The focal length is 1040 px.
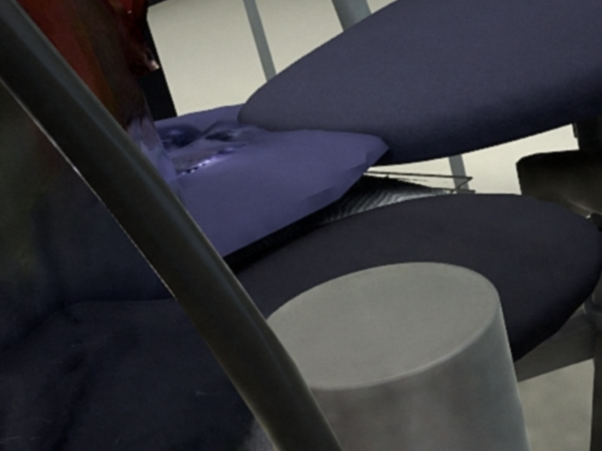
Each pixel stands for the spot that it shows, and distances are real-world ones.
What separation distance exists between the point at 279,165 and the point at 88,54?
219 millimetres

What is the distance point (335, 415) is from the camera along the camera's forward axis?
0.522 feet

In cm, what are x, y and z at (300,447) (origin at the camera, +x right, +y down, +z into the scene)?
(0.0, 1.9, 8.9)

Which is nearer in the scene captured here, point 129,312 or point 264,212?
point 129,312

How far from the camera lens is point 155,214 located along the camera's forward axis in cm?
8.7

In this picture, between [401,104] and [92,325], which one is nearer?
[92,325]

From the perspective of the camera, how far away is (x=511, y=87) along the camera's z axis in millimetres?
687

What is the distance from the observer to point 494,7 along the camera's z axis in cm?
84.1

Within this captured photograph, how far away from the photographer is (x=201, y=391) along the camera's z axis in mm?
444

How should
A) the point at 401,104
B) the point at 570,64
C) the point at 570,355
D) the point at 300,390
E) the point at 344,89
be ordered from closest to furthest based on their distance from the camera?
the point at 300,390 < the point at 570,64 < the point at 401,104 < the point at 344,89 < the point at 570,355

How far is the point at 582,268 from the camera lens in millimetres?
512

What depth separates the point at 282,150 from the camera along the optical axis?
0.697m

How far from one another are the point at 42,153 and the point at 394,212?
22.2 centimetres

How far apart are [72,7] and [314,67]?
0.383m

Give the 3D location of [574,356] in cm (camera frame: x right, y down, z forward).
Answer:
(28.7, 13.7, 108.5)

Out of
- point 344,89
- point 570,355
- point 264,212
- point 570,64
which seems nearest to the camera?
point 264,212

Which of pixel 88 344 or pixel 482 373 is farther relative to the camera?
pixel 88 344

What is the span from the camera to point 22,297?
46.2 centimetres

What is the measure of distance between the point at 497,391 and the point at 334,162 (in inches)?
19.87

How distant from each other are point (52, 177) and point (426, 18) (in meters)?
0.490

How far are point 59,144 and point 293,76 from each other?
75.5 cm

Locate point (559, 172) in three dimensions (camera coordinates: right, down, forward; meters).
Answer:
(0.236, -0.048, 0.954)

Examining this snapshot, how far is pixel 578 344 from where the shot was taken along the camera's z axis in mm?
1080
